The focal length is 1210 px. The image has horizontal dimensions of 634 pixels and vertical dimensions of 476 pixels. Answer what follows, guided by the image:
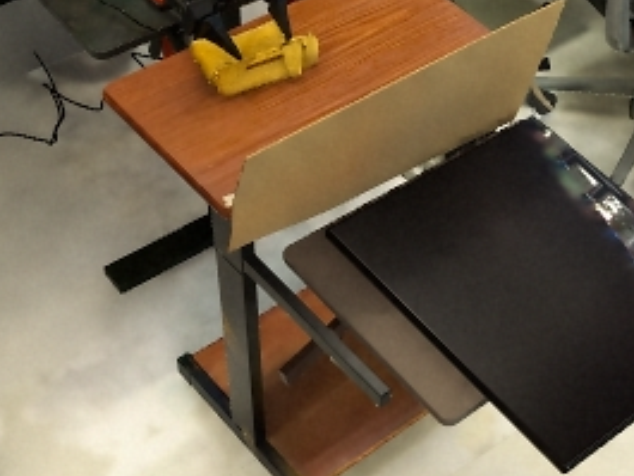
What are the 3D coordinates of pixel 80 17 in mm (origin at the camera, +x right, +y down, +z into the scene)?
(-394, -369, 2101)

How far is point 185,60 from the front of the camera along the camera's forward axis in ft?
6.440

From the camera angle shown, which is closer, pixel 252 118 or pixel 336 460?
pixel 252 118

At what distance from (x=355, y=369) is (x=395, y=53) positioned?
1.821ft

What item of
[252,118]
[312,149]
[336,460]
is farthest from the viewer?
[336,460]

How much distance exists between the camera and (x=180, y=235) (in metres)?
2.666

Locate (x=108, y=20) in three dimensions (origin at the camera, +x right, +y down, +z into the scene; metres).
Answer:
(-0.347, -0.366, 2.098)

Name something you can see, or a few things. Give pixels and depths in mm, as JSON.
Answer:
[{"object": "brown cardboard sheet", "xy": [460, 77], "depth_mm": 1821}]

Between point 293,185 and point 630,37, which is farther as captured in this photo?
point 630,37

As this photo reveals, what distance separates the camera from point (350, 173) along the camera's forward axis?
184.0 centimetres

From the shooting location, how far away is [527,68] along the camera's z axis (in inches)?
76.67

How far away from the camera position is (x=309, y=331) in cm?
180.5

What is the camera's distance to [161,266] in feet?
8.563

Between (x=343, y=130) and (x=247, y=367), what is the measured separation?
22.19 inches

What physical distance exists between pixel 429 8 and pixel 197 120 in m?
0.475

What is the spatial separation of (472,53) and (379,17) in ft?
1.013

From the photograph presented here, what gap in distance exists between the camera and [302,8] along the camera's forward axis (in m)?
2.062

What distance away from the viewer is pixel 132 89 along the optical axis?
191.4 centimetres
